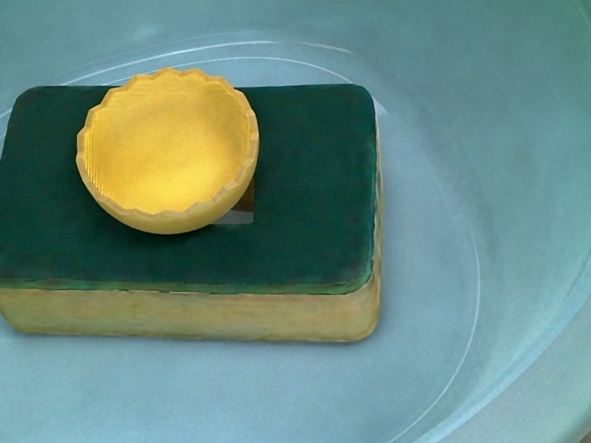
point x=164, y=252 compared to point x=21, y=38, nearer - Point x=164, y=252
depth at point x=231, y=40 - 33.4 cm
range to the small yellow cup at x=165, y=161 - 26.7 cm
measured depth of point x=27, y=436 - 25.9 cm
point x=354, y=44 vs point x=134, y=346 nearer - Point x=134, y=346
